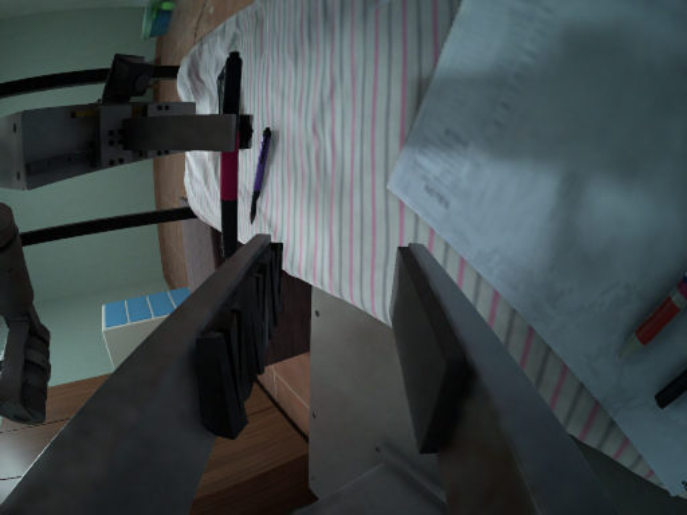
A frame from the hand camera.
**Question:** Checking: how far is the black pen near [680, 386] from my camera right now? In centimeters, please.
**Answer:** 9.7 centimeters

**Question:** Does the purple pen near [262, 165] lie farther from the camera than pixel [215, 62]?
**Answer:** No

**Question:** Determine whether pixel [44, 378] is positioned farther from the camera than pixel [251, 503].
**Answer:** No

